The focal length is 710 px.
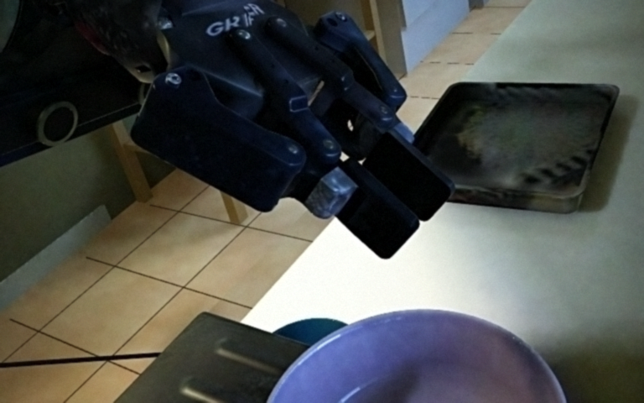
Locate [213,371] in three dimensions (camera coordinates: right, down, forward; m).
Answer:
(-0.056, 0.088, 0.367)

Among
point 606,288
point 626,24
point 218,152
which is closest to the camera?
point 218,152

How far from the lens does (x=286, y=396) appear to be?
295mm

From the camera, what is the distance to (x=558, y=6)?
1.34 meters

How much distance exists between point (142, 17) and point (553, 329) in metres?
0.54

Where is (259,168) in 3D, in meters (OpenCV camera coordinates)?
(-0.022, -0.012, 0.249)

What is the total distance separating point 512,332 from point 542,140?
0.36 meters

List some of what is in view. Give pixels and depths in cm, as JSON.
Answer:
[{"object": "dark baking tray", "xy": [480, 124], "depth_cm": 102.9}]

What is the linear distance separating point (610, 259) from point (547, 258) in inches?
2.51

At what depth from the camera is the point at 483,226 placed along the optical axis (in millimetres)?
835

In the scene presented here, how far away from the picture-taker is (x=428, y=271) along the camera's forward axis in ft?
2.59

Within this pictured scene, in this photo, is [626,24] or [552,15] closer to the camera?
[626,24]

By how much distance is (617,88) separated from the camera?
97.4 cm

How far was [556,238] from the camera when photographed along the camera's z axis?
789 millimetres

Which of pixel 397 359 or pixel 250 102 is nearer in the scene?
pixel 250 102

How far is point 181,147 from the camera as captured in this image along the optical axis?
24.9cm

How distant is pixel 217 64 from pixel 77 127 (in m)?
0.12

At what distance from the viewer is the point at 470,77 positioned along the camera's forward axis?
1.17 m
